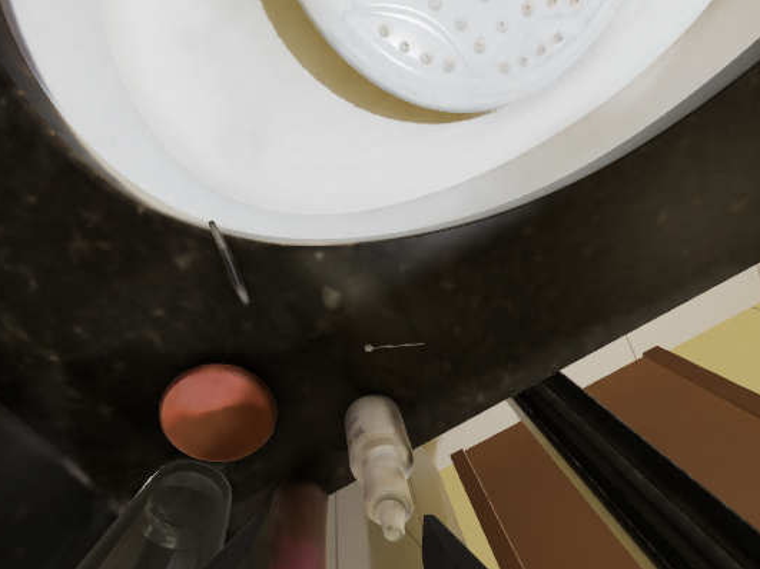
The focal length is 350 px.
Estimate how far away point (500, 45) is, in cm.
16.5
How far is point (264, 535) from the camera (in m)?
0.094
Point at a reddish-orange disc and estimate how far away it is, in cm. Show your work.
Pixel: (239, 421)
Opposite edges: (158, 413), (275, 413)
Apparent size = 275 − 158 = 117 px
True size ≈ 5.7 cm
Depth = focal length × true size ÷ apparent size = 350 × 5.7 ÷ 117 = 17.1 cm
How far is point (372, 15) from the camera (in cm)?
15.2
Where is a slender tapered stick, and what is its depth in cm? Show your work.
Pixel: (231, 272)
Opposite edges: (212, 220), (246, 304)
Apparent size = √((246 − 212)² + (304 − 220)²) = 91 px
True size ≈ 4.0 cm
Depth = focal length × true size ÷ apparent size = 350 × 4.0 ÷ 91 = 15.4 cm
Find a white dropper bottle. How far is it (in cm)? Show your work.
Pixel: (372, 416)
Opposite edges: (347, 443), (406, 433)
Apparent size = √((406 − 347)² + (443 − 433)²) = 60 px
True size ≈ 2.8 cm
Depth = focal length × true size ÷ apparent size = 350 × 2.8 ÷ 60 = 16.3 cm
